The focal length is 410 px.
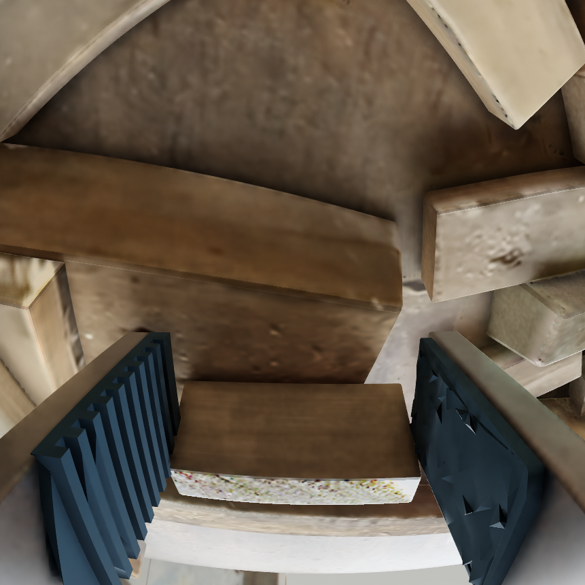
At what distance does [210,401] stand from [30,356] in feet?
0.122

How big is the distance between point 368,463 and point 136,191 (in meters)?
0.067

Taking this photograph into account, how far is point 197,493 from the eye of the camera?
0.235 feet

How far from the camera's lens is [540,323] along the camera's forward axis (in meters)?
0.078

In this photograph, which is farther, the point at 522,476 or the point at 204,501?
the point at 204,501

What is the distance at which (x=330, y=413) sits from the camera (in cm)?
7.8

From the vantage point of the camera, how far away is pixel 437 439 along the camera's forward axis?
0.193ft

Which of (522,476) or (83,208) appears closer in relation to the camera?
(522,476)

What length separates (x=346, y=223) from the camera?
0.264ft

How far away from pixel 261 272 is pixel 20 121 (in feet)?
0.196

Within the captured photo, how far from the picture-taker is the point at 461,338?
0.068 metres

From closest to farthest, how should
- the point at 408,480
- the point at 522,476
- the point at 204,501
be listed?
the point at 522,476 < the point at 408,480 < the point at 204,501

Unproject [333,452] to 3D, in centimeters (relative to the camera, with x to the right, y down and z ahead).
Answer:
(0.7, 2.9, 7.0)

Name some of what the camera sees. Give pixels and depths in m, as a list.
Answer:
- block [263,456]: 0.070 m

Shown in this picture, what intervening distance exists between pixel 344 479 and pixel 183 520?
0.348 feet

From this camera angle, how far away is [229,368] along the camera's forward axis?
3.35 inches

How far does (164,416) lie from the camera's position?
0.068 m

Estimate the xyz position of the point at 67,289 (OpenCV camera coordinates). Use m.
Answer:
(-0.045, -0.001, 0.073)
